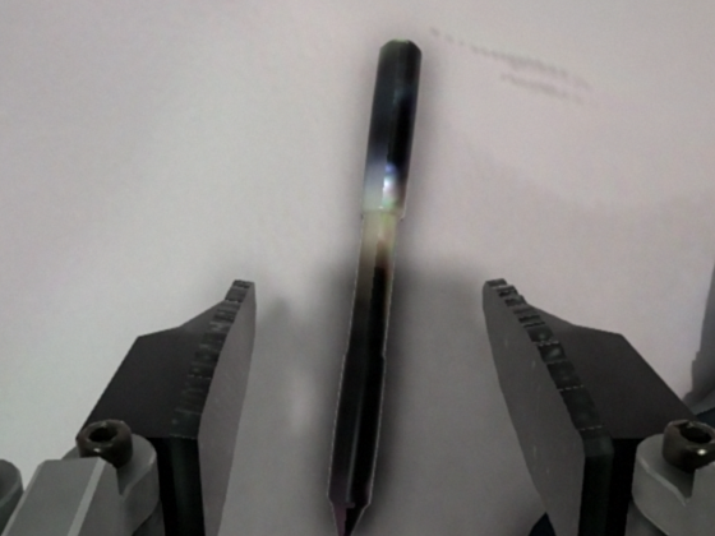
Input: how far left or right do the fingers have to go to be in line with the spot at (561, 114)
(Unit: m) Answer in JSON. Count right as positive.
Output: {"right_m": 0.060}
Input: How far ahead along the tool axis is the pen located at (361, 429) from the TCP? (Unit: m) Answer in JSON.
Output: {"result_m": 0.024}
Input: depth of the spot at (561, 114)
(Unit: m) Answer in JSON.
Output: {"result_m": 0.205}
